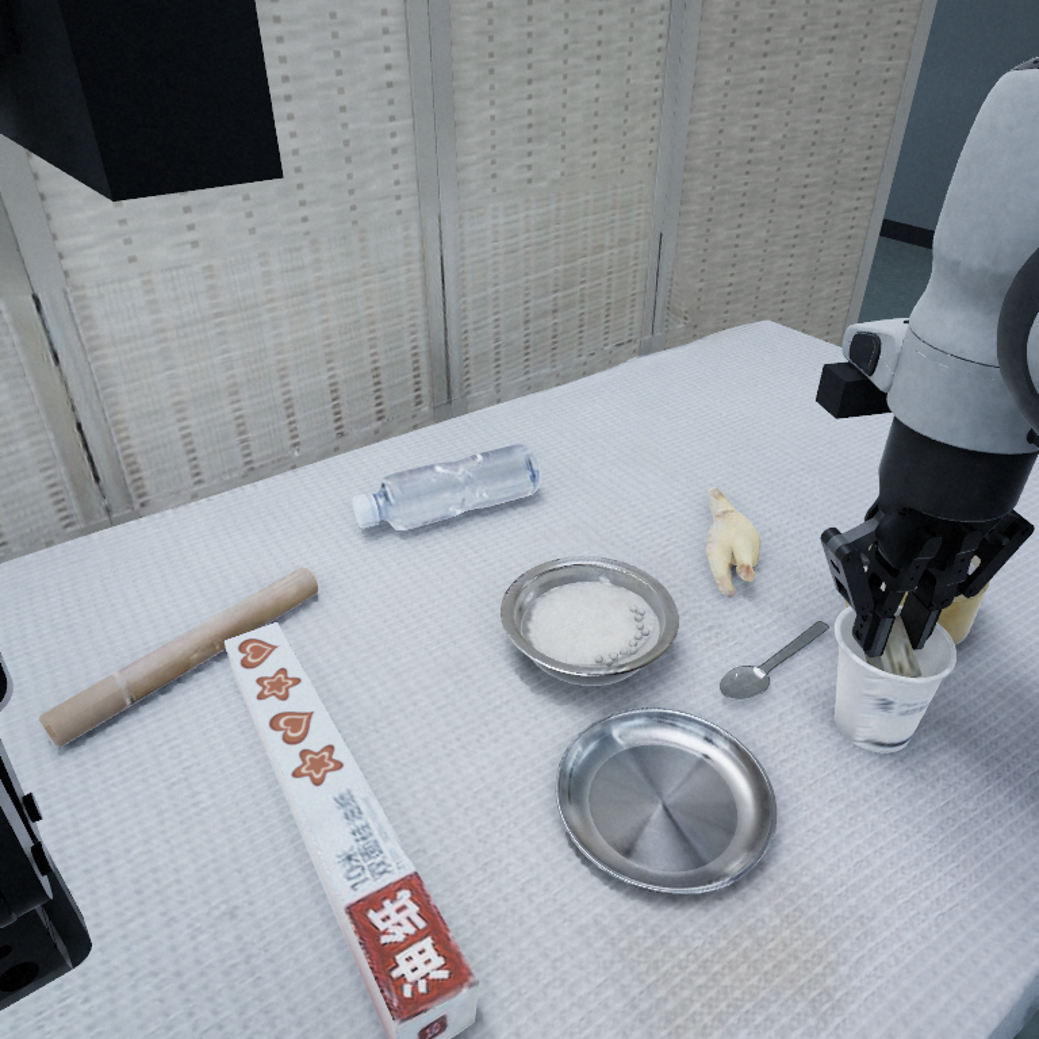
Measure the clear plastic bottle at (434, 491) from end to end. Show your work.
True size ≈ 16.1 cm
Endpoints: (377, 507), (538, 465)
Size in pixels = √((538 − 377)² + (507 − 465)²) = 166 px
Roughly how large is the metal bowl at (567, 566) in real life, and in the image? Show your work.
True size ≈ 13.5 cm
Endpoints: (502, 620), (678, 620)
Size in pixels = 678 − 502 = 176 px
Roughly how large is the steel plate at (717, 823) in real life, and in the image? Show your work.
True size ≈ 14.1 cm
Endpoints: (556, 800), (776, 800)
Size in pixels = 776 − 556 = 220 px
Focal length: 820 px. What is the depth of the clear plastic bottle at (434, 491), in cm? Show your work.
Distance = focal length × true size ÷ size in pixels = 820 × 16.1 ÷ 166 = 79.5 cm
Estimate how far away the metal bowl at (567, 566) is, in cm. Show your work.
Distance = focal length × true size ÷ size in pixels = 820 × 13.5 ÷ 176 = 62.9 cm
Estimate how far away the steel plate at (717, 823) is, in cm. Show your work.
Distance = focal length × true size ÷ size in pixels = 820 × 14.1 ÷ 220 = 52.6 cm
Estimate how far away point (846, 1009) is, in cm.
43.4
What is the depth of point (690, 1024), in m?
0.43
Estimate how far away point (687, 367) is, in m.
1.08
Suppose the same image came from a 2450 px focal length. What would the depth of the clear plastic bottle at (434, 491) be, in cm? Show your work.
Distance = focal length × true size ÷ size in pixels = 2450 × 16.1 ÷ 166 = 237.6 cm
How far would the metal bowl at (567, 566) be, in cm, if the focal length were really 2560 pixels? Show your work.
Distance = focal length × true size ÷ size in pixels = 2560 × 13.5 ÷ 176 = 196.4 cm
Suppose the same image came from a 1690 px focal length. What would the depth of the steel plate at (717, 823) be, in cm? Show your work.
Distance = focal length × true size ÷ size in pixels = 1690 × 14.1 ÷ 220 = 108.3 cm
